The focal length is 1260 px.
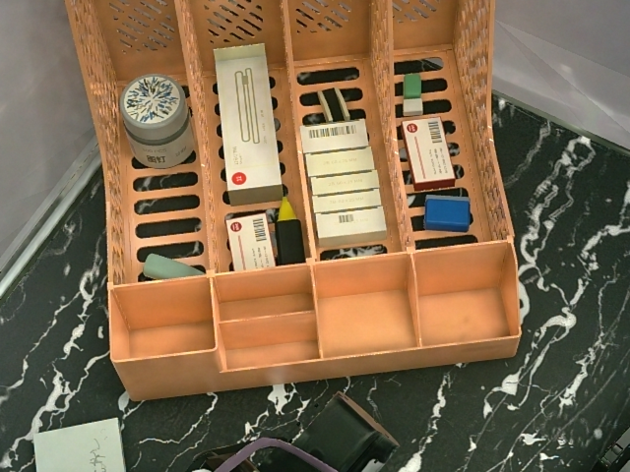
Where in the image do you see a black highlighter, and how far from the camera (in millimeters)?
(286, 255), 1096 millimeters

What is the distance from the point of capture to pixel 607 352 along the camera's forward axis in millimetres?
1063

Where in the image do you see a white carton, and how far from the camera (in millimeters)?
(238, 133), 1138 millimeters

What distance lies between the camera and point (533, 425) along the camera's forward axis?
1.036m

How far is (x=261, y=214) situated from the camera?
111.4 cm

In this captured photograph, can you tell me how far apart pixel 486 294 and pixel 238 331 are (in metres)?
0.218

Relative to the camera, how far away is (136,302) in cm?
103.7

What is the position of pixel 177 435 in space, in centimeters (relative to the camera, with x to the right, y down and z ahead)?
(-11.3, 16.5, 104.3)

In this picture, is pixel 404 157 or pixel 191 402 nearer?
pixel 191 402

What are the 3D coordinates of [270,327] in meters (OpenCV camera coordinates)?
(-0.037, 0.076, 1.042)

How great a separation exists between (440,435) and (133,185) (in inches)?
14.25

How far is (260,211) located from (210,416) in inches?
7.76

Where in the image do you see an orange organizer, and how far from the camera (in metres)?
[464, 308], 1.084 metres

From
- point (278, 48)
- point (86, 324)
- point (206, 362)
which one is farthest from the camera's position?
point (278, 48)

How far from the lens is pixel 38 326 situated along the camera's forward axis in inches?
43.05

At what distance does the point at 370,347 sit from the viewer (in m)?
1.049

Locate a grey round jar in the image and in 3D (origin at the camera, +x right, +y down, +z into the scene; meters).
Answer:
(169, 156), at (-0.131, -0.071, 1.138)

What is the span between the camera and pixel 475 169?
1.144 metres

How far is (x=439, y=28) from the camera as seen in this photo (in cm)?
118.3

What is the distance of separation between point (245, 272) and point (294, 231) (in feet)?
0.350

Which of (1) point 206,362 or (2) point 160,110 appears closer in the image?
(1) point 206,362
